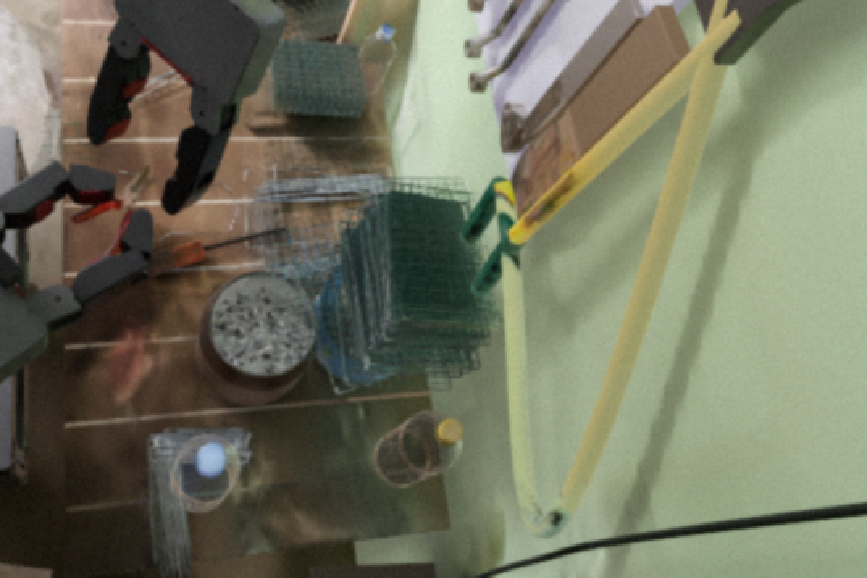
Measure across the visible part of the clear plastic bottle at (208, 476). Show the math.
Actual size ≈ 6.6 cm
Edge pixels: (177, 453), (229, 491)
Size in pixels = √((229 - 177)² + (491 - 453)²) = 64 px
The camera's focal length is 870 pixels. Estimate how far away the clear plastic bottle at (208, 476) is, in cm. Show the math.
Depth = focal length · actual size / size in pixels = 870 · 6.6 / 64 = 89.7 cm
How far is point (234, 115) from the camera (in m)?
0.948
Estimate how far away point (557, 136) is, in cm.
73.7
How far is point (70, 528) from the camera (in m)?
0.974
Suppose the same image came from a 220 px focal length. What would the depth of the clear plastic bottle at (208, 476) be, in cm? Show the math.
Depth = focal length · actual size / size in pixels = 220 · 6.6 / 64 = 22.7 cm
